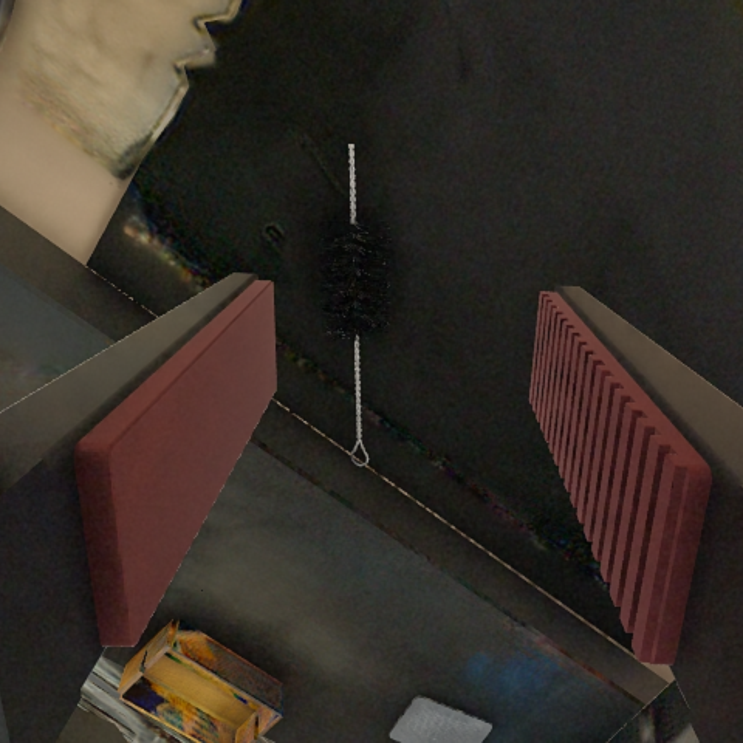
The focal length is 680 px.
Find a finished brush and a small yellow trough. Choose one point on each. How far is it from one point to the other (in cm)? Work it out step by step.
Finished brush: pixel (350, 273), depth ≈ 24.1 cm
Small yellow trough: pixel (174, 680), depth ≈ 24.6 cm
Gap across the image ≈ 16.1 cm
Depth gap = 24.6 - 24.1 = 0.5 cm
Distance = √(gap across the image² + depth gap²) = √(16.1² + 0.5²) = 16.1 cm
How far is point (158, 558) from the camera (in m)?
0.069
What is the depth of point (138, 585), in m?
0.064
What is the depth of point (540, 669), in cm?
27.6
